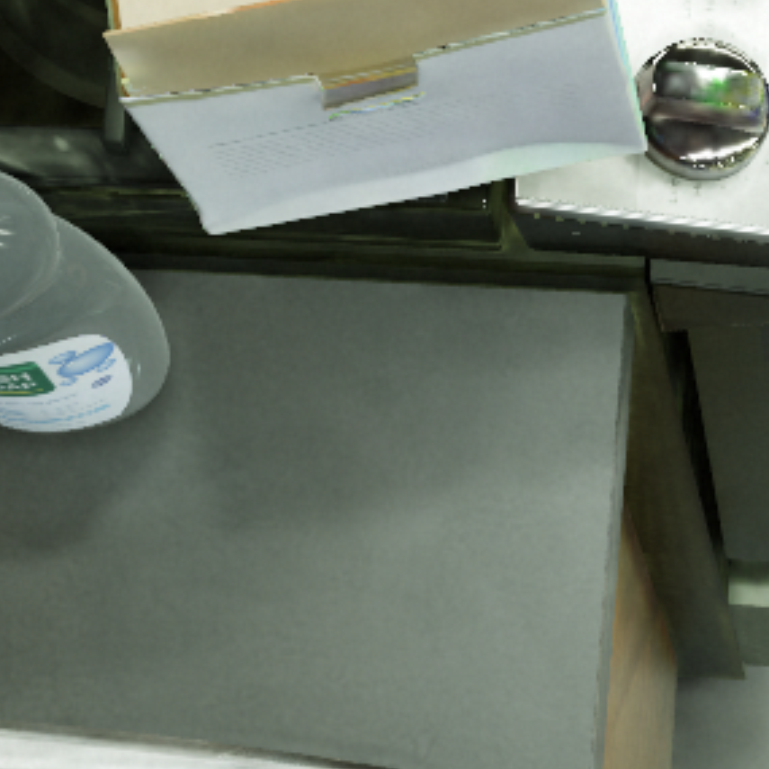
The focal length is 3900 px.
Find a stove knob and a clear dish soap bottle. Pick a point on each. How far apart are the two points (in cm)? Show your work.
Stove knob: at (716, 138), depth ≈ 137.9 cm
Clear dish soap bottle: at (60, 325), depth ≈ 136.1 cm
Gap across the image ≈ 24.1 cm
Depth gap = 137.9 - 136.1 = 1.8 cm
Distance = sqrt(gap across the image^2 + depth gap^2) = sqrt(24.1^2 + 1.8^2) = 24.2 cm
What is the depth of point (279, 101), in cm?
125.6
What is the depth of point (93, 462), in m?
1.49
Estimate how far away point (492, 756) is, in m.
1.42
